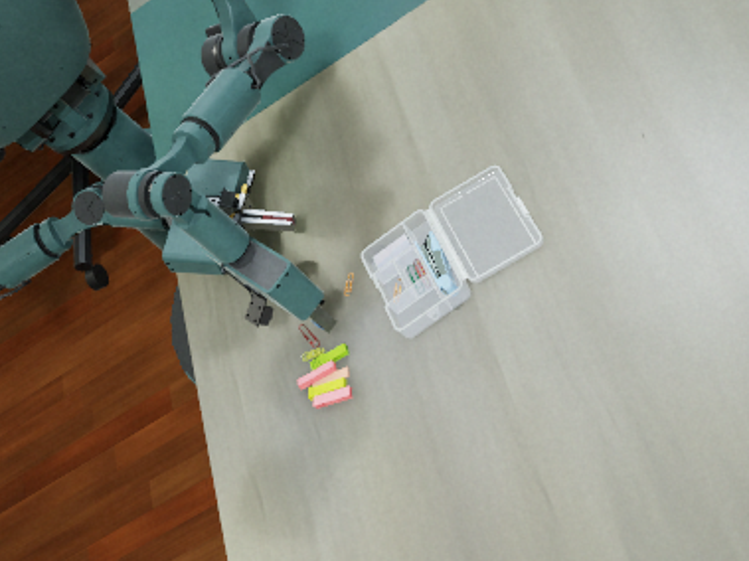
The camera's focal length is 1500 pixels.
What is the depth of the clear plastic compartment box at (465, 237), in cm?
180.4
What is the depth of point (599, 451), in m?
1.525
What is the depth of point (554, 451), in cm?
155.7
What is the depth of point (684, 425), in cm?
148.3
